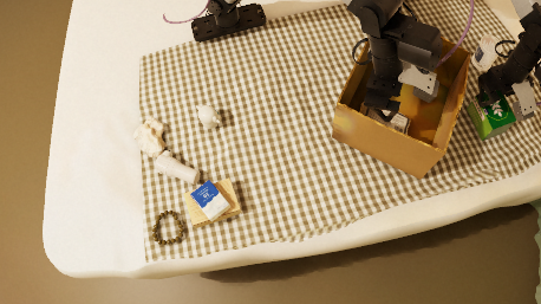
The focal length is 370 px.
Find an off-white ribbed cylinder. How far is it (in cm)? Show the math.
Pixel: (173, 166)
Endpoints: (158, 156), (194, 183)
Apparent span = sqrt((194 - 158)^2 + (183 - 156)^2) = 45 px
Real span: about 10.4 cm
Depth = focal length * real span / apparent span = 370 * 10.4 / 45 = 85.5 cm
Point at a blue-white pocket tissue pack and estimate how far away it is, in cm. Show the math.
Pixel: (214, 196)
Endpoints: (199, 186), (221, 214)
Apparent span = sqrt((221 - 199)^2 + (214 - 186)^2) = 36 px
Real span: about 7.3 cm
Depth = focal length * real span / apparent span = 370 * 7.3 / 36 = 75.0 cm
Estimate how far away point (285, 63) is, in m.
0.912
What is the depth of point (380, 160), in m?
0.785
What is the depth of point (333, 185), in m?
0.777
